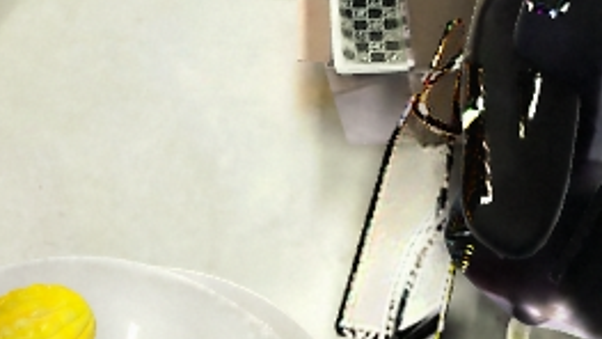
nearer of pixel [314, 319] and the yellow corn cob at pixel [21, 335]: the yellow corn cob at pixel [21, 335]
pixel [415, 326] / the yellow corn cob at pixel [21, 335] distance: 1.04 metres
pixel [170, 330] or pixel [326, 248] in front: pixel [170, 330]
